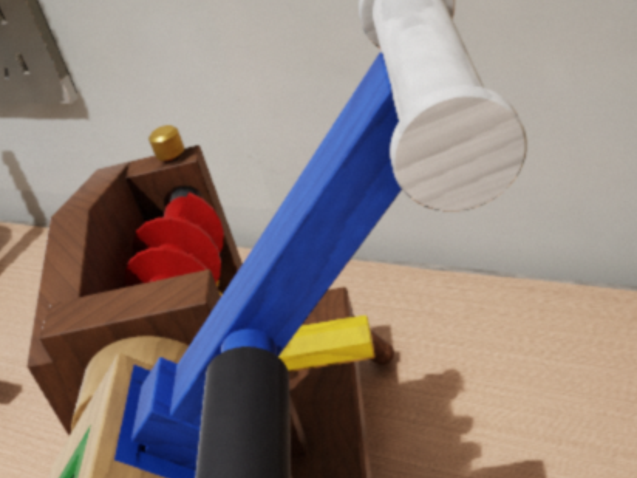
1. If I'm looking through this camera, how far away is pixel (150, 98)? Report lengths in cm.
47.9 cm
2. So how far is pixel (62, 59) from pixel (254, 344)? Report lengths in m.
0.407 m
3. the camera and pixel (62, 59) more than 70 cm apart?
nope
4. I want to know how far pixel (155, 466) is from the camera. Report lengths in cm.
14.4 cm
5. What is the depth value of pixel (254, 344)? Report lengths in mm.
129 mm
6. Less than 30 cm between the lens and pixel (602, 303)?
nope
